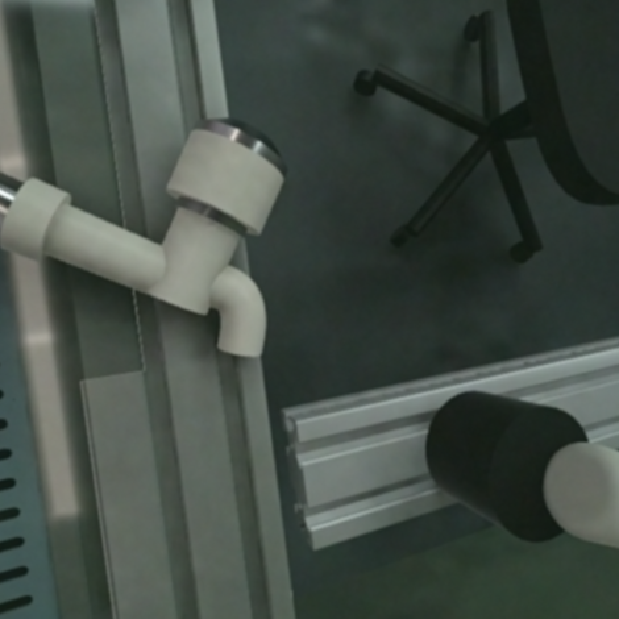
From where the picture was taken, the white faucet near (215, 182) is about 15cm away.
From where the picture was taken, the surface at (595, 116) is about 63cm away.
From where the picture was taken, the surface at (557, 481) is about 17cm away.
